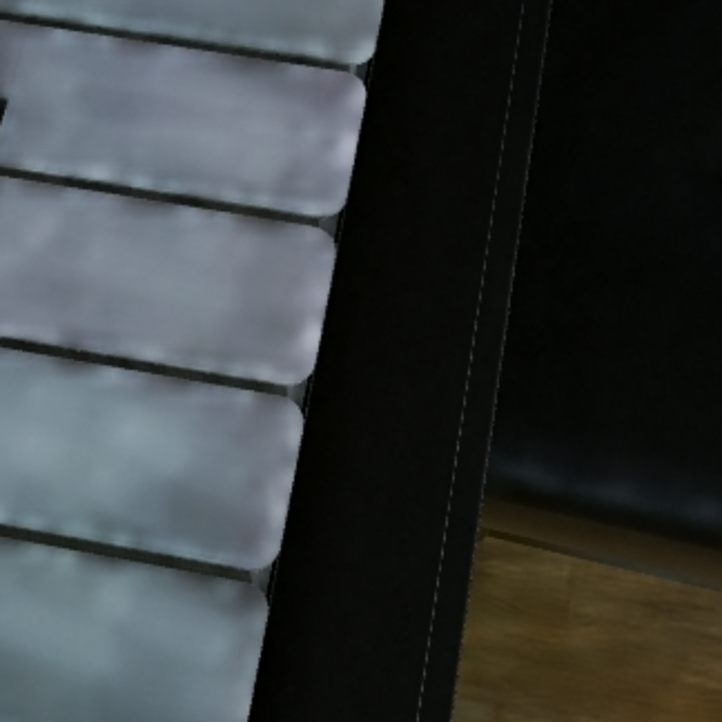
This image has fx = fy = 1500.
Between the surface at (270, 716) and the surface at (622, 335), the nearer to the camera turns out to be the surface at (270, 716).
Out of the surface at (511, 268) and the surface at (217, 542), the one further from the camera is the surface at (511, 268).
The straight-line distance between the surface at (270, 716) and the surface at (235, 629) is 0.02m.
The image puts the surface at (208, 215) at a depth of 0.19m.
